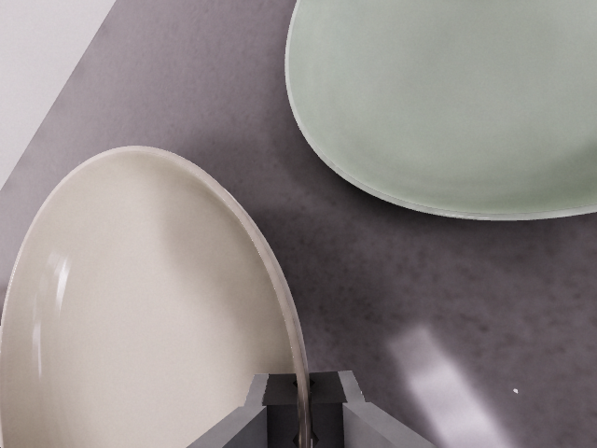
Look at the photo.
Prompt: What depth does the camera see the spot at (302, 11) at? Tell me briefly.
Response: The z-distance from the camera to the spot at (302, 11) is 13.2 centimetres.

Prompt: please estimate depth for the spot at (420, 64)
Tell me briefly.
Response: In this image, the depth of the spot at (420, 64) is roughly 12.1 centimetres.

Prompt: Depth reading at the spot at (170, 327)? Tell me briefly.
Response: Along the camera's viewing axis, the spot at (170, 327) is 11.3 centimetres out.

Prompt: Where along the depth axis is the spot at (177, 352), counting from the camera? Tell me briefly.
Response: The depth of the spot at (177, 352) is 11.0 centimetres.

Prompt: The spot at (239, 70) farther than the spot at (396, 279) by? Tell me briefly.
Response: The spot at (239, 70) sits deeper in the scene than the spot at (396, 279), by 6.3 centimetres.

